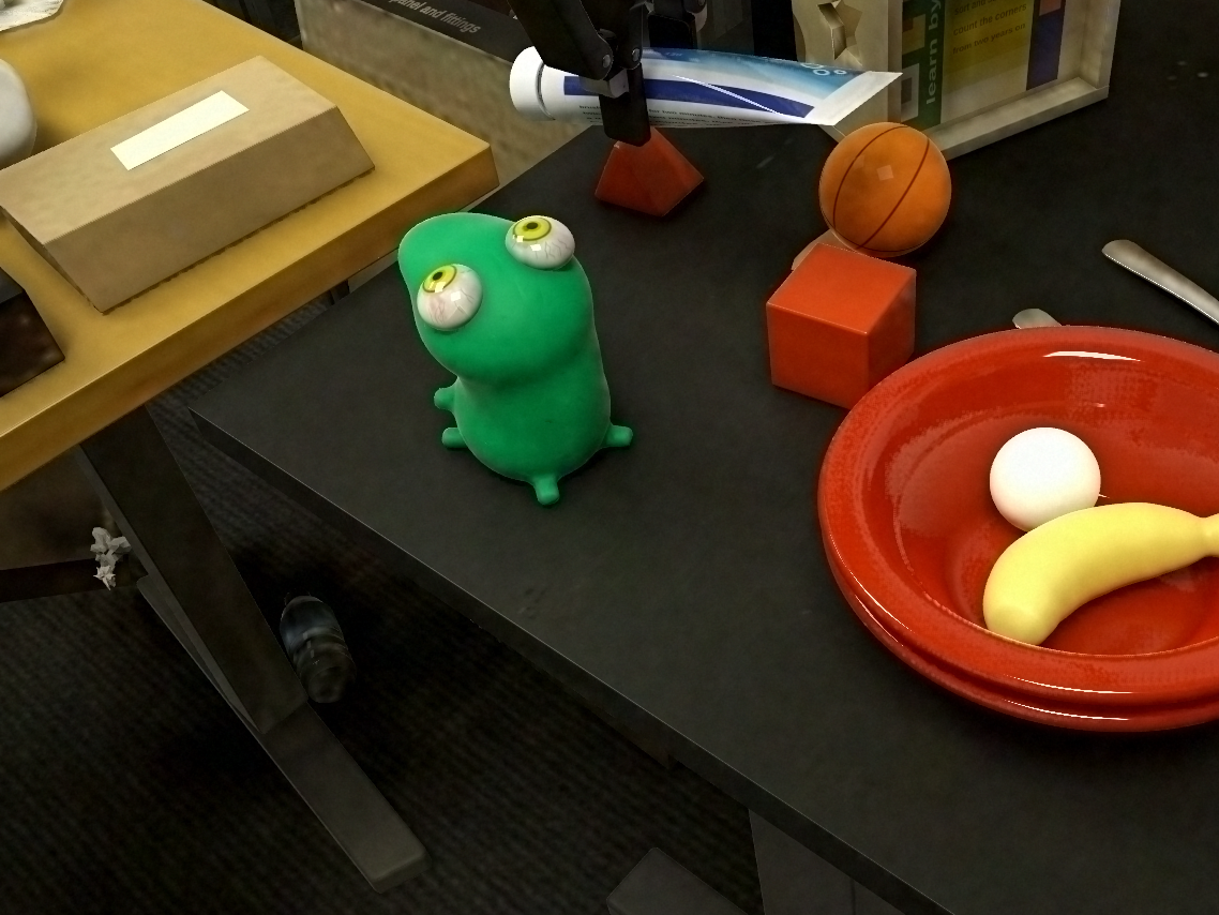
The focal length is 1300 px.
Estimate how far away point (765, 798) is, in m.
0.445
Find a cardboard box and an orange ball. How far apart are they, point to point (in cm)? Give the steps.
Cardboard box: at (217, 145), depth ≈ 64.5 cm
Orange ball: at (899, 205), depth ≈ 58.8 cm
Offset across the image ≈ 33.1 cm
Depth offset = 64.5 - 58.8 = 5.7 cm
Total distance = √(offset across the image² + depth offset²) = √(33.1² + 5.7²) = 33.6 cm
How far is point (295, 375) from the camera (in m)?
0.623
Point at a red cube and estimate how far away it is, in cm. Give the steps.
Pixel: (844, 323)
Edge pixels: (819, 400), (860, 253)
Size in pixels = √((860 - 819)² + (400 - 253)²) = 153 px
Real size ≈ 6.5 cm
Distance = focal length · real size / size in pixels = 1300 · 6.5 / 153 = 55.2 cm
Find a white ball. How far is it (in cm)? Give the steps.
Pixel: (1057, 484)
Edge pixels: (992, 495), (1093, 456)
Size in pixels = √((1093 - 992)² + (495 - 456)²) = 108 px
Real size ≈ 3.8 cm
Distance = focal length · real size / size in pixels = 1300 · 3.8 / 108 = 45.7 cm
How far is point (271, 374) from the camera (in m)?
0.626
